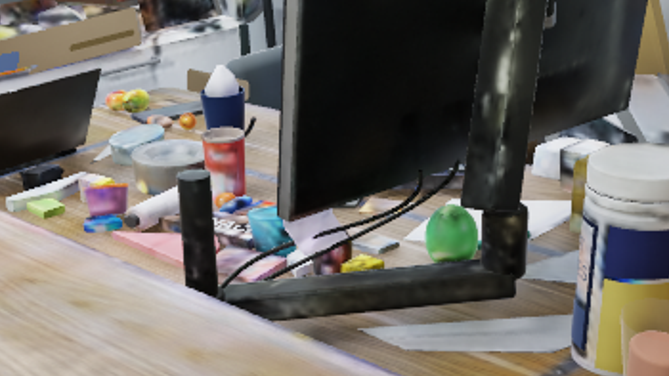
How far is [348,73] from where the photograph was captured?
1.12m

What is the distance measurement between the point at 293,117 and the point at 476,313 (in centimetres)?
31.2

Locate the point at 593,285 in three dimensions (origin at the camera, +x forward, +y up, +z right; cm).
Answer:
(107.3, -9.3, 24.5)

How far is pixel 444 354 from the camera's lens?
45.15 inches

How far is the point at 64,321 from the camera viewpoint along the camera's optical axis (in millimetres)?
992

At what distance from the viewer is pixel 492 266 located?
1153 millimetres

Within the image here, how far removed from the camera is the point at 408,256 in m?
1.38

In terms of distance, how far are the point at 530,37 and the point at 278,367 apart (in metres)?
0.44

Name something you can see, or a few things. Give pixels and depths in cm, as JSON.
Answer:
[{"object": "clear cup", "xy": [648, 357], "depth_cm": 96.9}, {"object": "wipes canister", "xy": [641, 188], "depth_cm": 101.6}]

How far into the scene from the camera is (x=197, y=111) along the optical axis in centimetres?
202.9

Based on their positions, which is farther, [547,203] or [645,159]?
[547,203]

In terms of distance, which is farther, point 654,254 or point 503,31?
point 503,31

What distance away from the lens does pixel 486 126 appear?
1.13 meters

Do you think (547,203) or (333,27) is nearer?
(333,27)

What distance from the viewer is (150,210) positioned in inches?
59.05

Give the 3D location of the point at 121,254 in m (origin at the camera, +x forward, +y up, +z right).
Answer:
(1.435, -0.087, -0.277)

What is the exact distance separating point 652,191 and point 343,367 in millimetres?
333

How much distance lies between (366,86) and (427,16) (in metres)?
0.10
